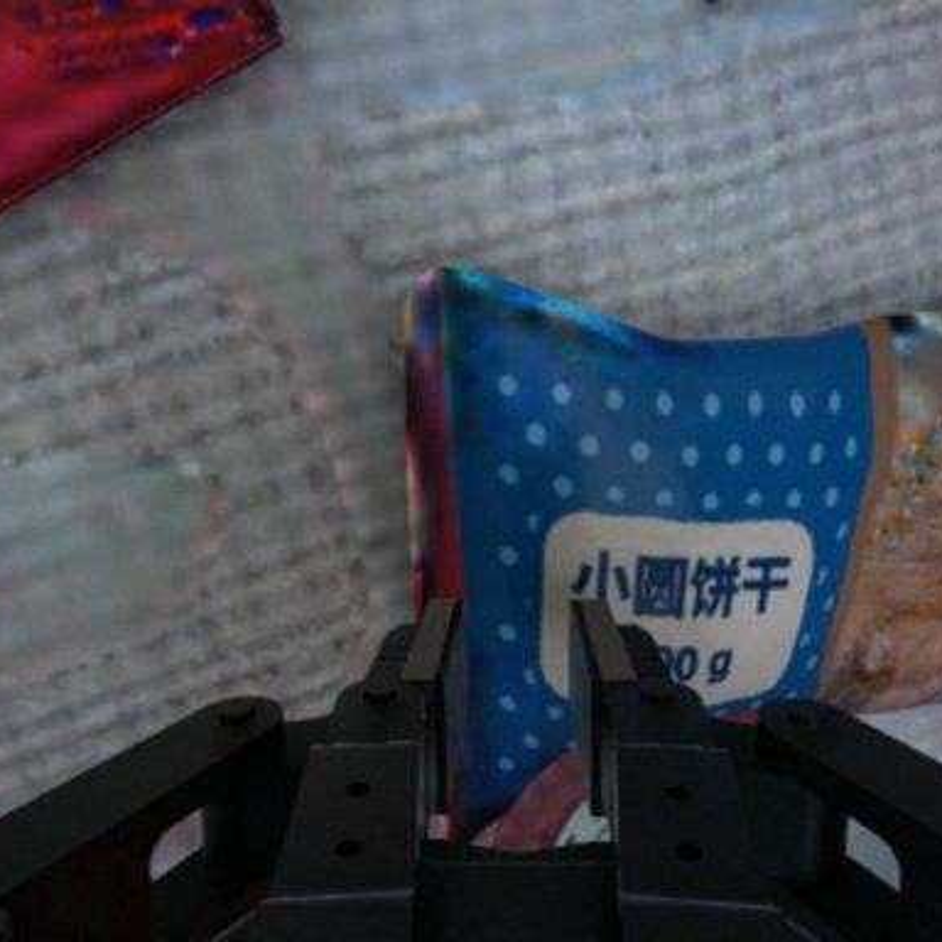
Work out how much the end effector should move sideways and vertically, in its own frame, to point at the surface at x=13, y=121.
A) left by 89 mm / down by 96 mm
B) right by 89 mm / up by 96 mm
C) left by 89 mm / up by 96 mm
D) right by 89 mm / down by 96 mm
C
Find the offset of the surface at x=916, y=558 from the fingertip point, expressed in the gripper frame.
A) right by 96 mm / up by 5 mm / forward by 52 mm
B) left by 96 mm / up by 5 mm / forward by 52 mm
A
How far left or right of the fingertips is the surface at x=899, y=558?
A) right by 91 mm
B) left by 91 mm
A
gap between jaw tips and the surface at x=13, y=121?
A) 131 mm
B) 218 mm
A
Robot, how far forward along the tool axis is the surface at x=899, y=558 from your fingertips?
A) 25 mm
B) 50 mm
B
